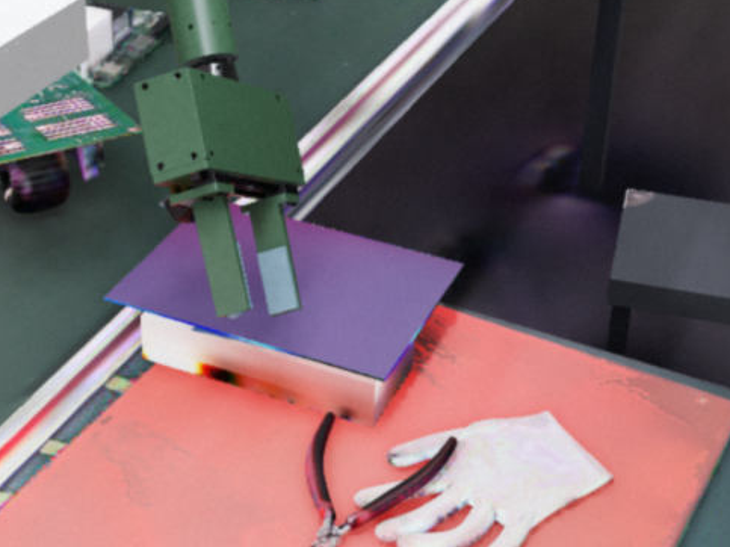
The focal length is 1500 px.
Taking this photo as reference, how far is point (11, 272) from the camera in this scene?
1.298 m

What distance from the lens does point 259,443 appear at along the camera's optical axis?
44.10 inches

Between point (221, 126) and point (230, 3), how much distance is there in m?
0.785

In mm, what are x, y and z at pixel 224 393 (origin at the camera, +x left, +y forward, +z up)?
(108, 1166, -92)

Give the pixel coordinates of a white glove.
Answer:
(510,493)

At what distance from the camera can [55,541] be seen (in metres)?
1.034

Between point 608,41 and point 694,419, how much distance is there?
160.2 centimetres

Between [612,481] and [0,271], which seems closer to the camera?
[612,481]

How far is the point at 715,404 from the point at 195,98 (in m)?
0.477

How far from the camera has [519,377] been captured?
3.912 feet

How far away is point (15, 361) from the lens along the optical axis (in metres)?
1.198

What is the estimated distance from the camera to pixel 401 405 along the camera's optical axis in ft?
3.805

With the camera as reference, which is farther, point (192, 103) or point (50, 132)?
point (50, 132)

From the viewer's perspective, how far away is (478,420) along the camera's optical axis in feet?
3.764

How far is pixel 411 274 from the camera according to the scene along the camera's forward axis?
1.230m

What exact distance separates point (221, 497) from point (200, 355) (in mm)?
140

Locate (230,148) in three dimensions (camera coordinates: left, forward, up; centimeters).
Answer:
(9.2, 102.2, 8.5)

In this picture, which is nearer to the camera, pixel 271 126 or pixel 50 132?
pixel 271 126
